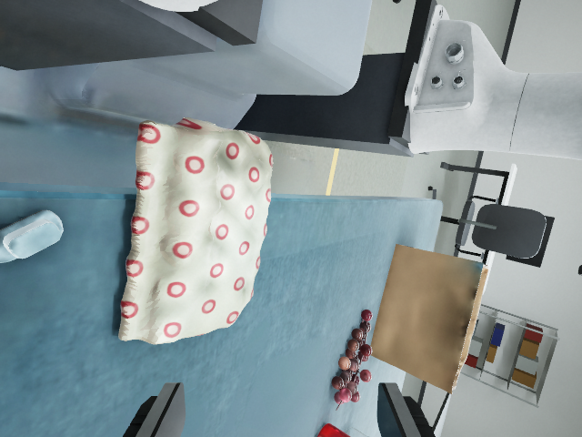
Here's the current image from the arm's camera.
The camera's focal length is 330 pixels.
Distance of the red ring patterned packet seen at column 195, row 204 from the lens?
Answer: Approximately 20.7 cm
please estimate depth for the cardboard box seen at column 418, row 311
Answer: Approximately 62.6 cm
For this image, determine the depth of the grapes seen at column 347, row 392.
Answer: Approximately 52.9 cm
